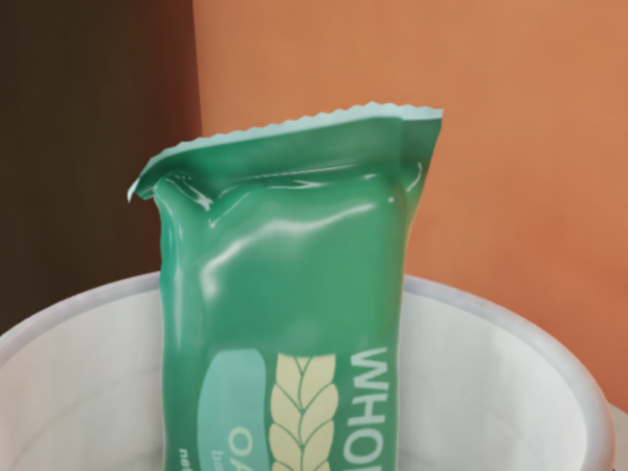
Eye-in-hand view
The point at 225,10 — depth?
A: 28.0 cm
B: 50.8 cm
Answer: B
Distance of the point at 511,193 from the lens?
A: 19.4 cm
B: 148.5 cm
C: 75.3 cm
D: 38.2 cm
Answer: D
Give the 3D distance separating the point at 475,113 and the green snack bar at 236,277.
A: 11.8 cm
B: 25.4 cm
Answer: B
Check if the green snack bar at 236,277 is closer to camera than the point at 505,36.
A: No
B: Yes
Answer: B
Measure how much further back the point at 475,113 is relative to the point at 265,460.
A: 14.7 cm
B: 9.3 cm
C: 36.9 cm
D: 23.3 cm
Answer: D
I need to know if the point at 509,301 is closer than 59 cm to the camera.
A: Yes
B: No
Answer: A
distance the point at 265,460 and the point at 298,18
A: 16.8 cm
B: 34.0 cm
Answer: B
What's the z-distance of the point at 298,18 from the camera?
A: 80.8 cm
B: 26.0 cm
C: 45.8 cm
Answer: C
